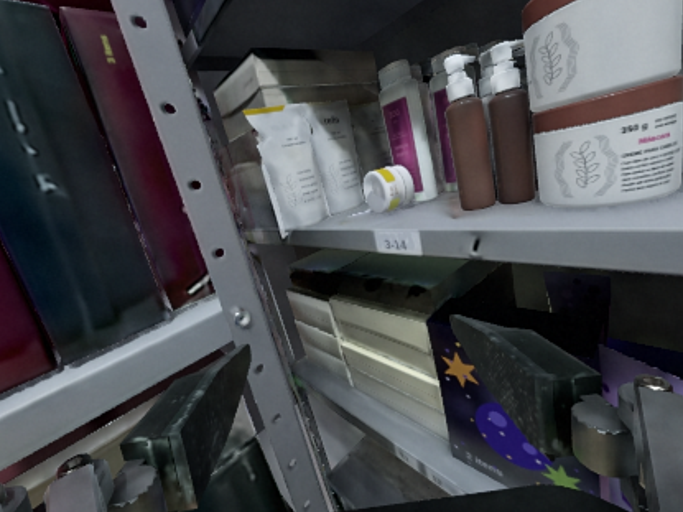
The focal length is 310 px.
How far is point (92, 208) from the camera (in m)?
0.199
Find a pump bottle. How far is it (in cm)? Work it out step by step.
Position in the image: (466, 153)
Edges: (462, 97), (478, 210)
Size in pixels = sqrt((478 - 462)^2 + (210 - 97)^2) = 114 px
True size ≈ 11.4 cm
Depth = focal length * true size / size in pixels = 310 * 11.4 / 114 = 31.0 cm
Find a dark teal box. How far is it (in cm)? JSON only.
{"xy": [37, 181], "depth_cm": 18.1}
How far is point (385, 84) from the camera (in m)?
0.438
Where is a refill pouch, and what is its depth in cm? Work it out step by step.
Position in the image: (298, 186)
Edges: (272, 107), (313, 223)
Size in pixels = sqrt((313 - 272)^2 + (223 - 107)^2) = 123 px
True size ≈ 18.9 cm
Depth = focal length * true size / size in pixels = 310 * 18.9 / 123 = 47.6 cm
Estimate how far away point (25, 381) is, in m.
0.183
